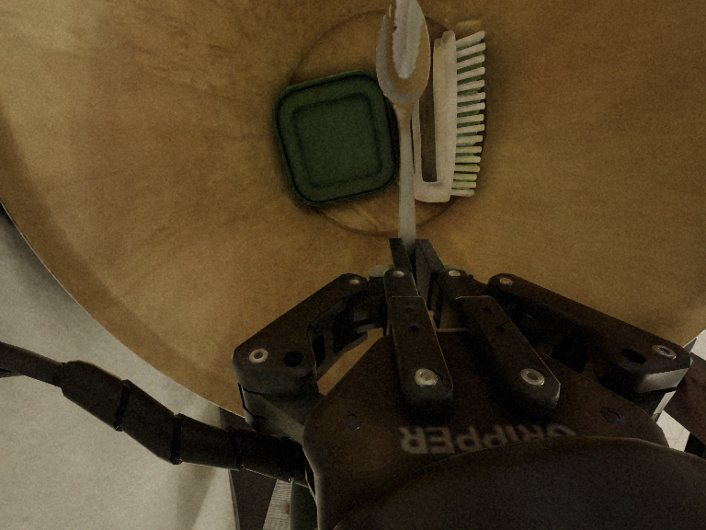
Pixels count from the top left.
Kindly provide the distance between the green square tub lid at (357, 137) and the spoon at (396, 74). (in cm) 6.0
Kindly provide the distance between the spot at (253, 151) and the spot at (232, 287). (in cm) 9.7
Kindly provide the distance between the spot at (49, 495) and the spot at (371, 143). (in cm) 26.6
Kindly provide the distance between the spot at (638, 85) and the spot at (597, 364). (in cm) 15.8
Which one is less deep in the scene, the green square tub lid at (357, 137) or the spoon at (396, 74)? spoon
